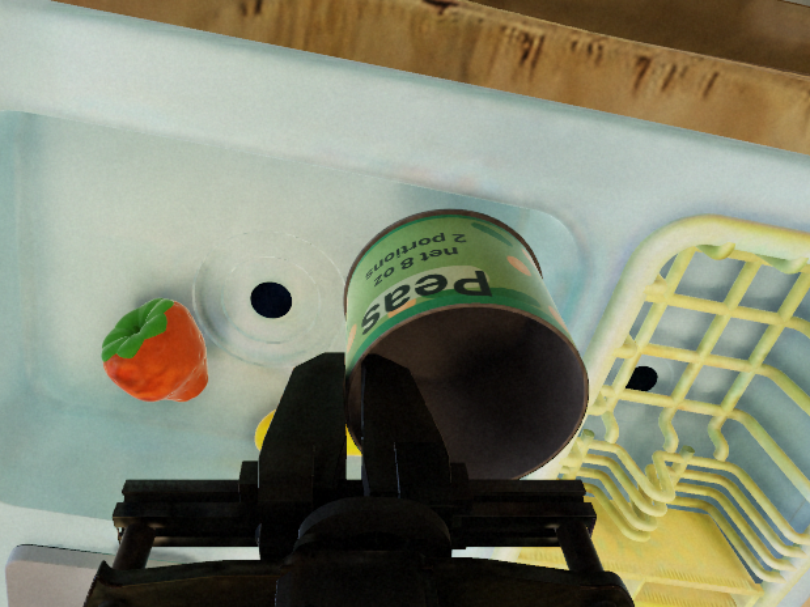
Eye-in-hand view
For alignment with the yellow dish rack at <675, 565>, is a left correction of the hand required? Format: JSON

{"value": false}

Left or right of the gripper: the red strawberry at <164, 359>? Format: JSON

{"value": "left"}

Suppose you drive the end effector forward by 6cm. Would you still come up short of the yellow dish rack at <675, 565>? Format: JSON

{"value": false}

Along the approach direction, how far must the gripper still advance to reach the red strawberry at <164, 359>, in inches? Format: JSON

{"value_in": 2.4}

